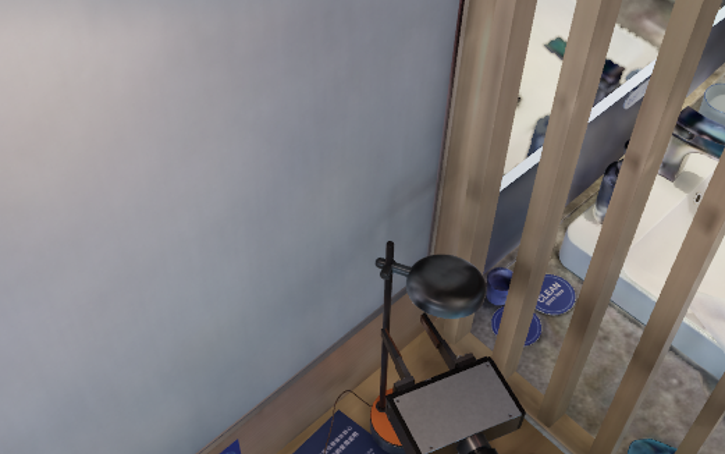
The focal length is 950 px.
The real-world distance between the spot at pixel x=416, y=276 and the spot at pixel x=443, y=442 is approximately 0.2 meters.
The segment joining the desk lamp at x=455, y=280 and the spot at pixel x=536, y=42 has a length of 0.3 meters.
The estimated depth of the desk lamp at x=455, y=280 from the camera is 1.2 meters.
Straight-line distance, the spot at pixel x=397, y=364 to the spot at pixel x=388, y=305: 0.1 meters.
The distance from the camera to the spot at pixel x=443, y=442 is 1.1 meters.
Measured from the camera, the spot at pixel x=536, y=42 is 1.3 meters away.
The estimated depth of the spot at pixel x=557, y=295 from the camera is 1.7 meters.
